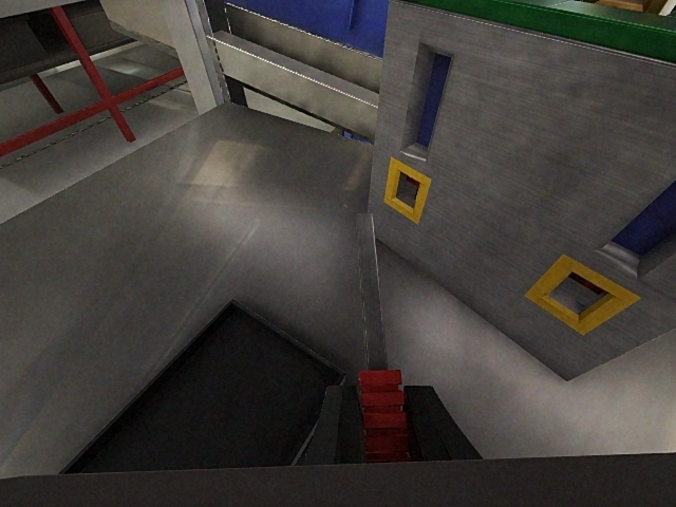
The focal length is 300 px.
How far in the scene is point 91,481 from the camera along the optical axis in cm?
1.8

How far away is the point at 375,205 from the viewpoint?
0.753 ft

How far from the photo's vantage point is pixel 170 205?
0.920 ft

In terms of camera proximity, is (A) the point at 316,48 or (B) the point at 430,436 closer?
(B) the point at 430,436

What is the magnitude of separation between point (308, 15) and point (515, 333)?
469mm

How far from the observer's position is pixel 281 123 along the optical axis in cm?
37.9

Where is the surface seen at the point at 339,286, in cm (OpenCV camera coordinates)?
(0.1, 2.5, 22.3)

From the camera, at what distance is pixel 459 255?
190 millimetres

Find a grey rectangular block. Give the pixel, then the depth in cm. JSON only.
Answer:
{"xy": [569, 126], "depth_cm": 11.2}

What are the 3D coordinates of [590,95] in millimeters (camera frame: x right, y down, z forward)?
(88, -55, 103)

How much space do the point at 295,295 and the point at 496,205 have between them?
5.61 inches

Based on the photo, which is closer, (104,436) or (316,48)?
(104,436)

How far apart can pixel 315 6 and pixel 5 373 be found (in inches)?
19.51

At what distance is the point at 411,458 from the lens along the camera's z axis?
0.372 feet

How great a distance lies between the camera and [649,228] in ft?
0.392

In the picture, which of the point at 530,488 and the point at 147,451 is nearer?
the point at 530,488

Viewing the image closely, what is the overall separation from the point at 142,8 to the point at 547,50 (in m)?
0.587

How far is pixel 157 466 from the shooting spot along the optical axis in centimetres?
15.1
